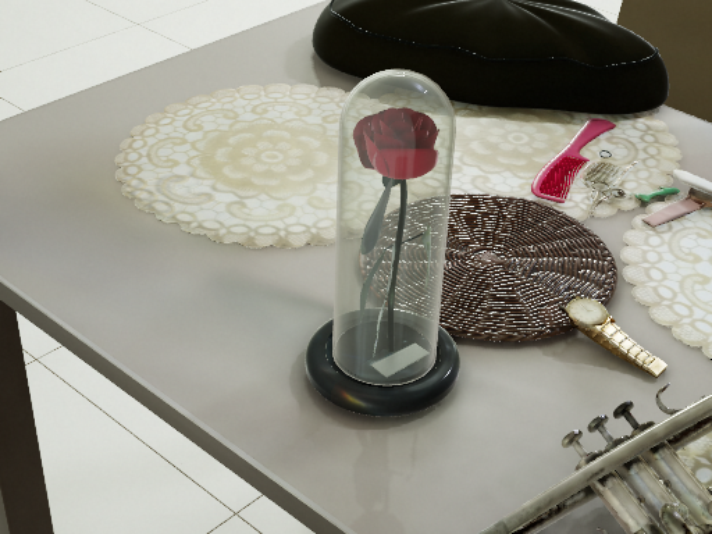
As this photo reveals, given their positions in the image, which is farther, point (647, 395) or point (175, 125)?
point (175, 125)

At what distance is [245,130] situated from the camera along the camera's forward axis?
137.4 centimetres

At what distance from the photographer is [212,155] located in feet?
4.34

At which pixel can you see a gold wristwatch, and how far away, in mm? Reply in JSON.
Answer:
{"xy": [581, 308], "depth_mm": 1059}

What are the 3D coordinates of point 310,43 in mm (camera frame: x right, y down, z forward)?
(-61, -299, 1585)

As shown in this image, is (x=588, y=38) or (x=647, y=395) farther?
(x=588, y=38)

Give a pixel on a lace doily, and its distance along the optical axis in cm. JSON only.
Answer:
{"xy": [242, 181], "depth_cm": 127.8}

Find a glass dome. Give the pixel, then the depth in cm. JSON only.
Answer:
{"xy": [381, 405], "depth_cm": 96.4}

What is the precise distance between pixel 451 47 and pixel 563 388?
55.3cm

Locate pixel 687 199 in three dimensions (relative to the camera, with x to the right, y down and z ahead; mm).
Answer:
(354, -72, 1263)

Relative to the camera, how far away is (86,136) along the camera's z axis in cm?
135.6

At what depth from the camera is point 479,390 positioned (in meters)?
1.01

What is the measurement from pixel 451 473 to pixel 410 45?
676mm

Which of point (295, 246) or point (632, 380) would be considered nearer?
point (632, 380)

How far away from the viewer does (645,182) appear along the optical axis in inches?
51.09

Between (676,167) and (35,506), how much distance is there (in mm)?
912

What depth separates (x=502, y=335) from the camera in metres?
1.06

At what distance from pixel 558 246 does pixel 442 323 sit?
0.582 ft

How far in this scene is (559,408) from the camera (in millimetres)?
989

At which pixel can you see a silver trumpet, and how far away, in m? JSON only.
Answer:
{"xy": [634, 452], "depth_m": 0.846}

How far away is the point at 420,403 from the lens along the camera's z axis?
0.97 meters
